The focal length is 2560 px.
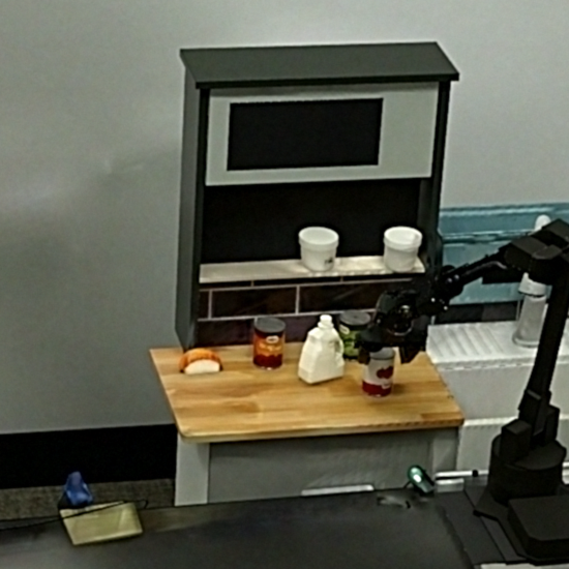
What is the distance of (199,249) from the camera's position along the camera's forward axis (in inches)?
138.33

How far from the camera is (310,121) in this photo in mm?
3461

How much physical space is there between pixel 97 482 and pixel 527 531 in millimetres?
1335

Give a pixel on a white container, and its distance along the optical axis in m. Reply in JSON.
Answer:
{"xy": [323, 255], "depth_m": 3.561}

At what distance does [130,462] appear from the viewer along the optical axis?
14.327 ft

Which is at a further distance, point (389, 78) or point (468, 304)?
point (468, 304)

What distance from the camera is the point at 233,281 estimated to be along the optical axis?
11.810ft

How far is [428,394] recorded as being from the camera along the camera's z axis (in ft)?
11.640

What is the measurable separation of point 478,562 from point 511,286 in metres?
0.621

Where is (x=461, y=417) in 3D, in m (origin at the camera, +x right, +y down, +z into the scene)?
(0.243, 0.182, 3.495)

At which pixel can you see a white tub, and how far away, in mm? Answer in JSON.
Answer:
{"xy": [403, 257], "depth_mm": 3577}

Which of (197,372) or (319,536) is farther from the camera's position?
(197,372)

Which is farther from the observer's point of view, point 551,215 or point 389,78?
point 551,215

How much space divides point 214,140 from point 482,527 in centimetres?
63.9

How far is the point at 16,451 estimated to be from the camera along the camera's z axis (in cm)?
430.8

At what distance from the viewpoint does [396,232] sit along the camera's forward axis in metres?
3.596

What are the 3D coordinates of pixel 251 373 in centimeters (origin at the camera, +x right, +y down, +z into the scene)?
(-4.6, 12.5, 357.4)

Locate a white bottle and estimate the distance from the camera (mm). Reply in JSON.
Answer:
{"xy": [322, 343], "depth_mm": 3536}

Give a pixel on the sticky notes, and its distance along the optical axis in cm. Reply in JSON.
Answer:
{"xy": [127, 520], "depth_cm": 325.9}

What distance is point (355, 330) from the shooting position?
11.812ft

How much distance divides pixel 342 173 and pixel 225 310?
0.274 meters
